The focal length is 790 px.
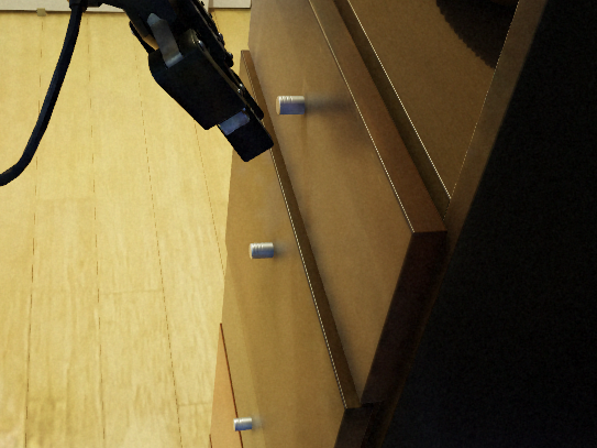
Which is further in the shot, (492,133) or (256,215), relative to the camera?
(256,215)

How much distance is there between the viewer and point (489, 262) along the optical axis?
1.096 ft

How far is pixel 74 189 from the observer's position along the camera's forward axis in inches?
75.70

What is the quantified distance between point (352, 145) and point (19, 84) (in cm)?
202.0

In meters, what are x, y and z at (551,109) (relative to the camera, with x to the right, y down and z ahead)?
(0.090, -0.041, 0.280)

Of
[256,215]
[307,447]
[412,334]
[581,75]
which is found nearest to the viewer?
[581,75]

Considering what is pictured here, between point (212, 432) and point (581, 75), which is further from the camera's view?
point (212, 432)

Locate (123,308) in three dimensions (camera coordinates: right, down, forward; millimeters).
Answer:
(-369, 179, 1674)

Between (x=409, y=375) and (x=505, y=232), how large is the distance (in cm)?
9.7

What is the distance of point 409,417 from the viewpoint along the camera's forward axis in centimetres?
41.0

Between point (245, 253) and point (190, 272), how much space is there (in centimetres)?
110.9

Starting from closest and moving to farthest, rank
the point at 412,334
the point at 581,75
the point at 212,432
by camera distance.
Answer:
the point at 581,75, the point at 412,334, the point at 212,432

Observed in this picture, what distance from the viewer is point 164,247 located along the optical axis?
182.0 centimetres

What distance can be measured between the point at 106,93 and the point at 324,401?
1.926m

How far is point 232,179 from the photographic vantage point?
73.3 cm

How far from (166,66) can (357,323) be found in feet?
0.522

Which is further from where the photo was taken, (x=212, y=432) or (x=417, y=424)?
(x=212, y=432)

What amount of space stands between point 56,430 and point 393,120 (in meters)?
1.245

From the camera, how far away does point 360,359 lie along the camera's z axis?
1.325ft

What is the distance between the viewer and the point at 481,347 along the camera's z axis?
378mm

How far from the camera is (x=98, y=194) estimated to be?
1.922m

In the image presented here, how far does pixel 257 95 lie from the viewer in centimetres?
60.7

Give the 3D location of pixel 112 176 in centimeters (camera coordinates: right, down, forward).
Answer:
(-46.4, -11.8, 197.6)
